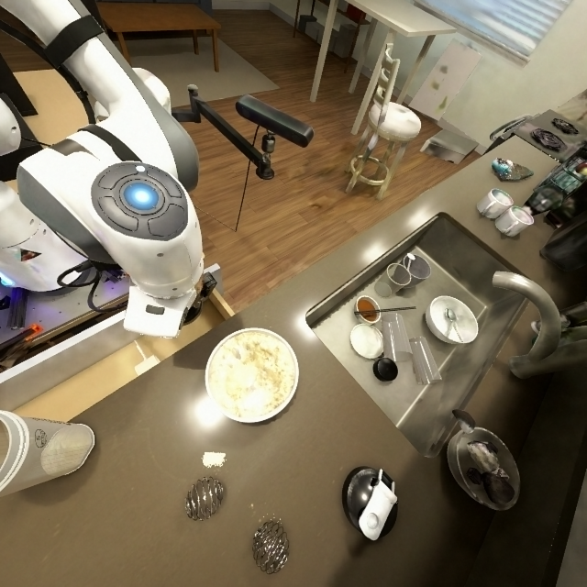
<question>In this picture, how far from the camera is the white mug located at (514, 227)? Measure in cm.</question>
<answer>83.5 centimetres</answer>
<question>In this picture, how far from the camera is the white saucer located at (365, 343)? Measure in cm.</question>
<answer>78.7 centimetres</answer>
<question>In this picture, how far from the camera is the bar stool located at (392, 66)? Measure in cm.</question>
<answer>153.1 centimetres</answer>
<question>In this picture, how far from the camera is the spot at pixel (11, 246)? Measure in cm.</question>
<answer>47.2 centimetres</answer>
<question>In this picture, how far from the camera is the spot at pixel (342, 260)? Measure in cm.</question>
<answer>69.1 centimetres</answer>
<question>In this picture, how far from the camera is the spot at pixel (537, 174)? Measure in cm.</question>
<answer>118.2 centimetres</answer>
